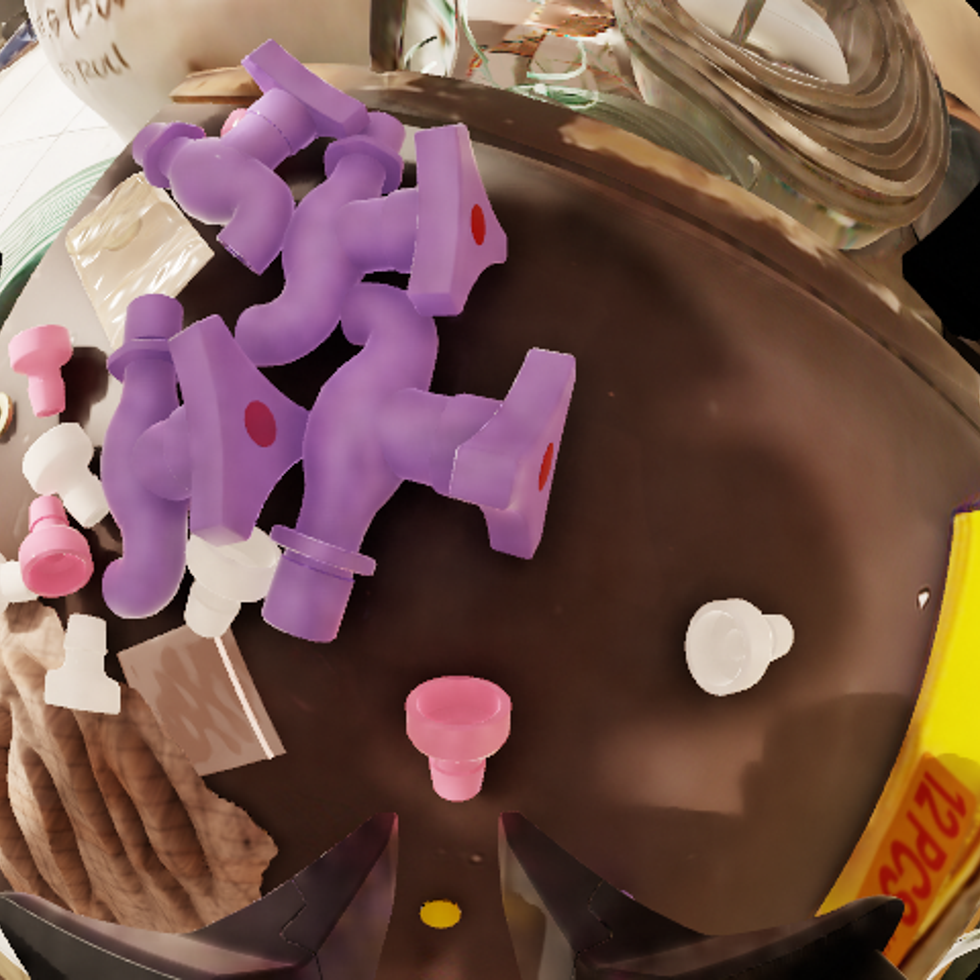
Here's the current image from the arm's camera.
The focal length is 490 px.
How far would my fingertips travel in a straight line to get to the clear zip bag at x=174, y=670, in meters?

0.089

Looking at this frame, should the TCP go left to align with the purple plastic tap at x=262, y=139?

yes

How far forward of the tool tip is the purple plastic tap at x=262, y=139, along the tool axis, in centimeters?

1.5

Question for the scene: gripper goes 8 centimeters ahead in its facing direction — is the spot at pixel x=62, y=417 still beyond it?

no

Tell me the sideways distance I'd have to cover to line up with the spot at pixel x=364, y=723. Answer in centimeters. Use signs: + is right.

-2.3

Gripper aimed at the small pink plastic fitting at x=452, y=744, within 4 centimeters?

yes

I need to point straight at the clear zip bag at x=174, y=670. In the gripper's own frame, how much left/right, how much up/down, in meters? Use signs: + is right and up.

-0.080, 0.023

